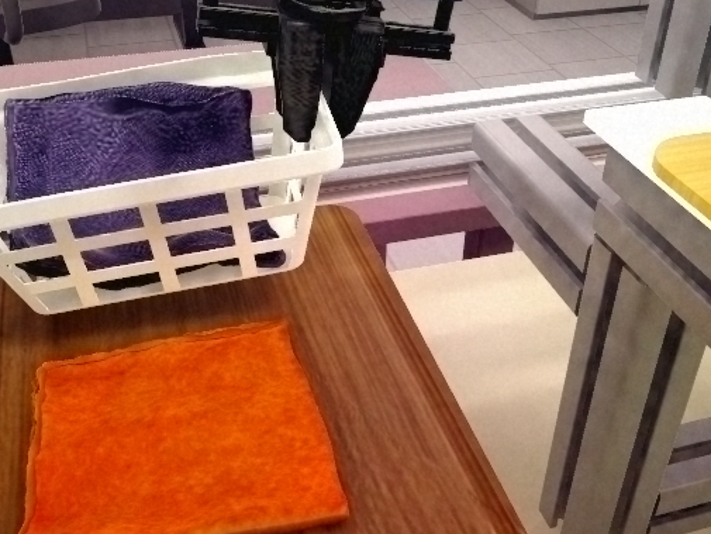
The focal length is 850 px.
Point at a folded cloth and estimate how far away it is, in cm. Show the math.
Position in the image: (258, 444)
Endpoints: (25, 478), (320, 414)
Apparent size = sqrt((320 - 25)^2 + (478 - 414)^2) = 302 px
True size: about 10.1 cm
Depth = focal length * true size / apparent size = 850 * 10.1 / 302 = 28.4 cm
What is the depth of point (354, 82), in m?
0.323
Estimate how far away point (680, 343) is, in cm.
34.2
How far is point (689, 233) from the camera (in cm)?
28.6
